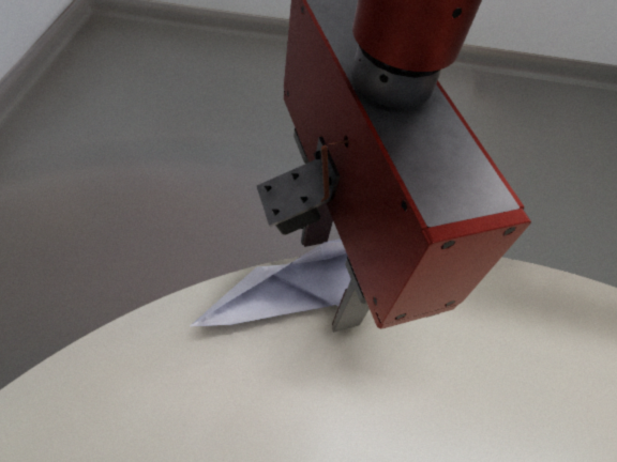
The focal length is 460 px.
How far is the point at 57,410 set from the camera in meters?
0.31

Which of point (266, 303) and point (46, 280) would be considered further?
point (46, 280)

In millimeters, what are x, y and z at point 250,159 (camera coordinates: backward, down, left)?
(-1315, -201, 163)

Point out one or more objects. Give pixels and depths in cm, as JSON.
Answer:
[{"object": "white folded paper boat", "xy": [295, 285], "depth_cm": 34.0}]

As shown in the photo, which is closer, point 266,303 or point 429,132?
point 429,132

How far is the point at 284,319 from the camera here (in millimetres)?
334

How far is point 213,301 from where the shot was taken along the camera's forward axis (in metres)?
0.34

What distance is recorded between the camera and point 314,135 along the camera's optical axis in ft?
0.81

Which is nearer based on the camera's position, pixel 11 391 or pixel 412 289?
pixel 412 289

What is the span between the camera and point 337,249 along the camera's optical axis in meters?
0.34

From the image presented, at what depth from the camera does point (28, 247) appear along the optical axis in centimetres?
118.8

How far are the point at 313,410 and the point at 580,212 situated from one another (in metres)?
1.14

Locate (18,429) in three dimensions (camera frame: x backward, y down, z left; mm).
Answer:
(-302, 126, 183)

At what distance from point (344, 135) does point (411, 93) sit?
0.119 ft

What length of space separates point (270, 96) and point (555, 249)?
92.2 cm

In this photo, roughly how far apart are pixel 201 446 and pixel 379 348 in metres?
0.13

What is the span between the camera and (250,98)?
1.45m

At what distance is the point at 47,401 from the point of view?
0.31m
